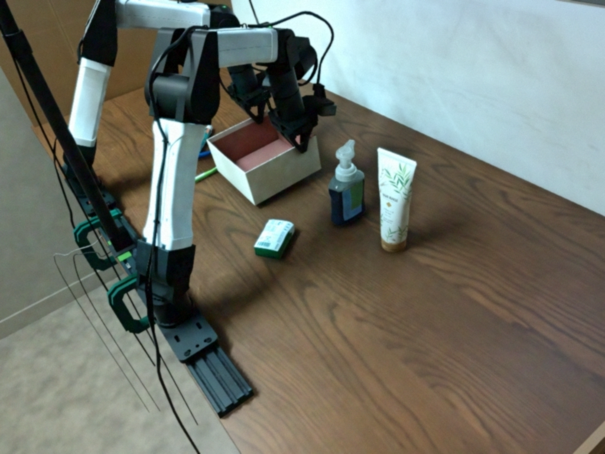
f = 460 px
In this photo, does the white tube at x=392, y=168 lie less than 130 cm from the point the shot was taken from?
yep
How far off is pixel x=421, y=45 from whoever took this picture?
Roughly 106.9 cm.
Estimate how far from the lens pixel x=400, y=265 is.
Approximately 86.6 cm.
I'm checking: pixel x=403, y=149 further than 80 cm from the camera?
yep
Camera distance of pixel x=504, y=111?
About 97.4 cm from the camera.
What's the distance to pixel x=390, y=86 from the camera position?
Maybe 121.6 cm.
